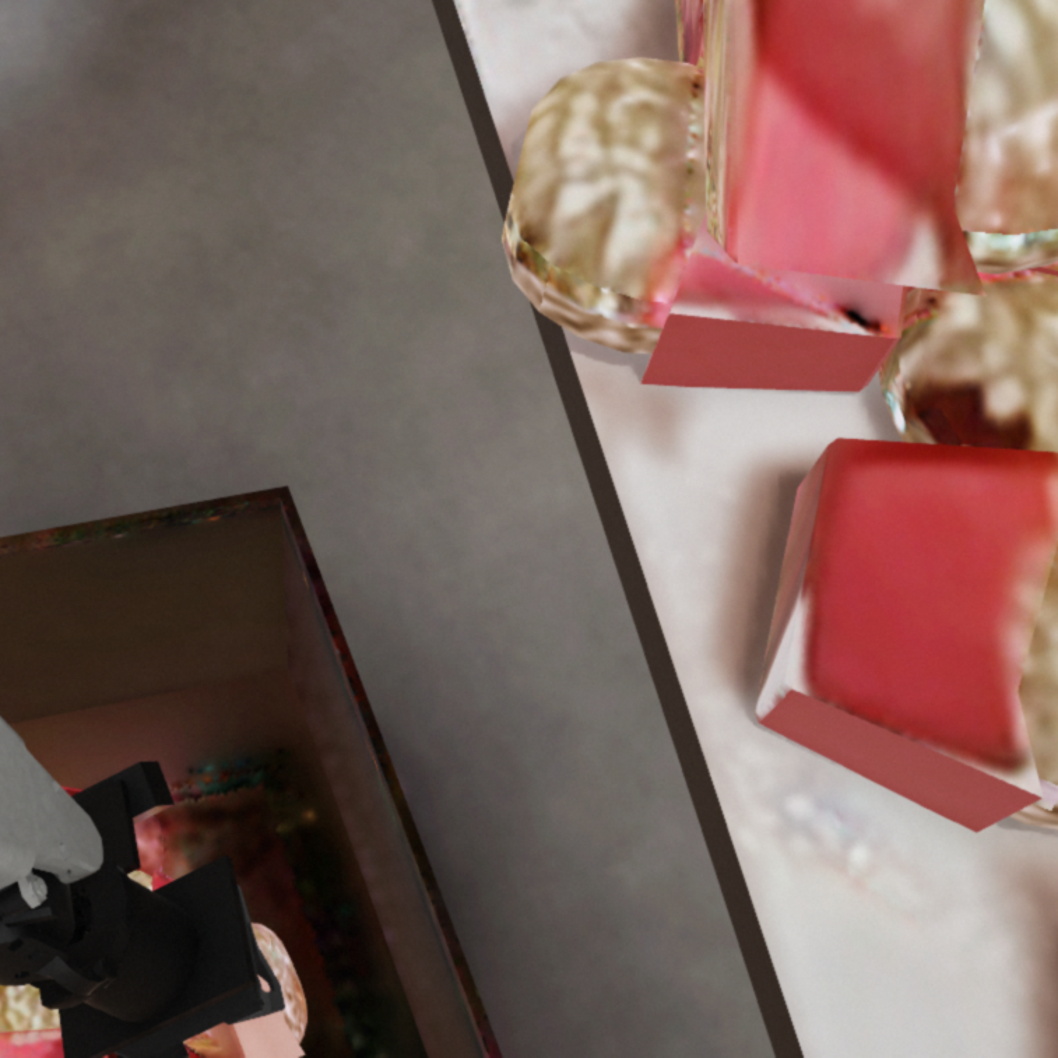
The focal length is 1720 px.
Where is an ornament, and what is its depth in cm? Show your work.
Pixel: (927, 562)
Endpoints: (986, 827), (1011, 448)
Size in pixels = √((1011 − 986)² + (827 − 448)²) = 380 px
Real size ≈ 7.7 cm
Depth = focal length × real size ÷ size in pixels = 1720 × 7.7 ÷ 380 = 34.9 cm
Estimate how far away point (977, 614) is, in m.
0.342
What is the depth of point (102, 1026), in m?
0.811
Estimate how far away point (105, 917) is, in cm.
76.4
